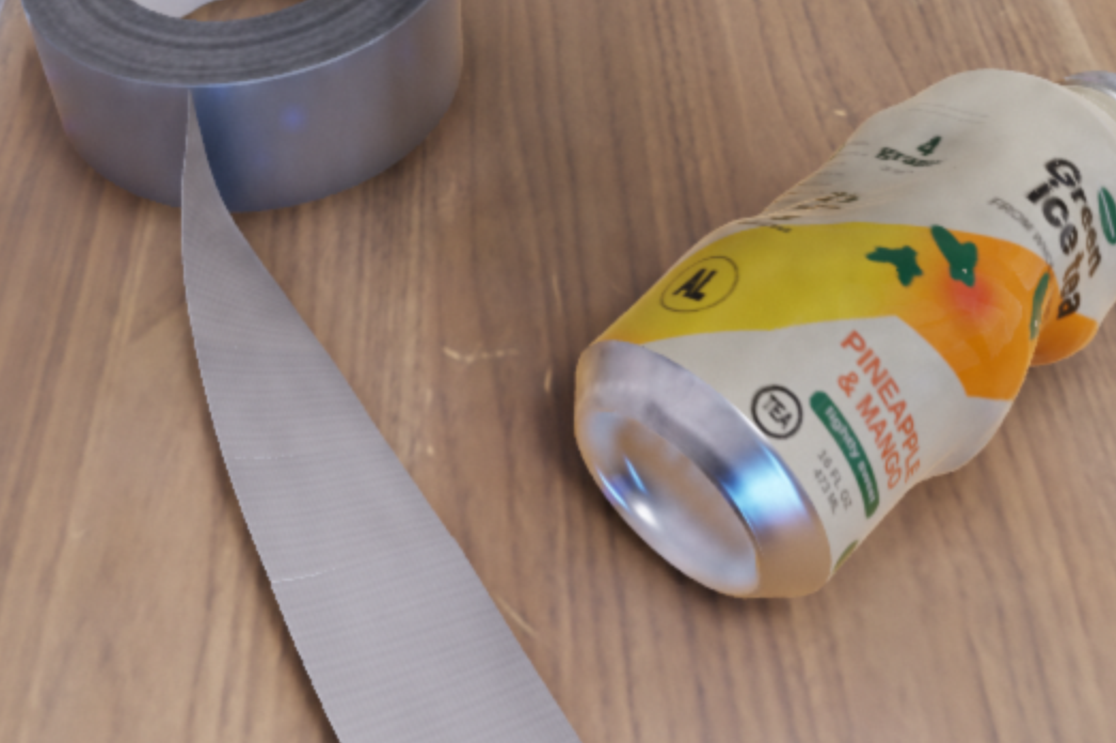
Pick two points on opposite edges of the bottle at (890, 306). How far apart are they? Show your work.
Physical span ≈ 7.0 cm
Endpoints: (789, 188), (996, 430)
Apparent span = √((996 - 789)² + (430 - 188)²) = 318 px
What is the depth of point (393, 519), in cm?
31.4
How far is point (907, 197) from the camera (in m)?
0.294
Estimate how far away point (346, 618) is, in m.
0.290
